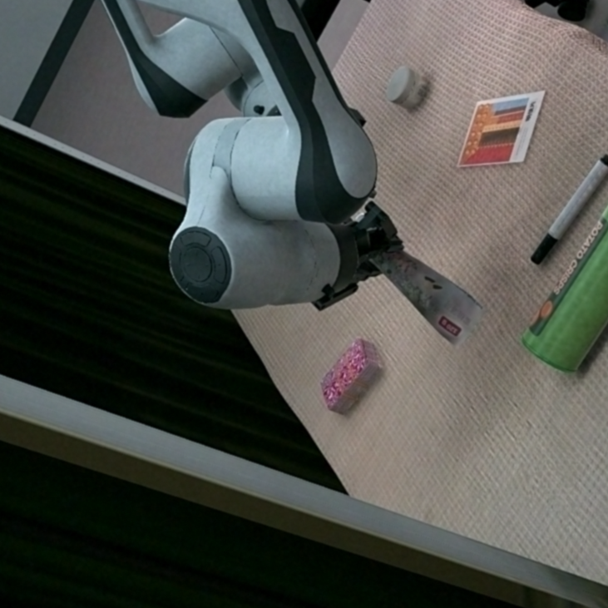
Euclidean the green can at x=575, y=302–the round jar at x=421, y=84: 0.63 m
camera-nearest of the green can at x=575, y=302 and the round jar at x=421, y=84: the green can
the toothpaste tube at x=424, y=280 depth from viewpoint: 1.63 m
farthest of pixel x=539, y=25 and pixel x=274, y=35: pixel x=539, y=25
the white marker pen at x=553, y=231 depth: 1.70 m
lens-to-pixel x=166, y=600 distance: 1.20 m
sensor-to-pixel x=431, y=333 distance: 1.87 m
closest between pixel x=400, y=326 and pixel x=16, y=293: pixel x=400, y=326
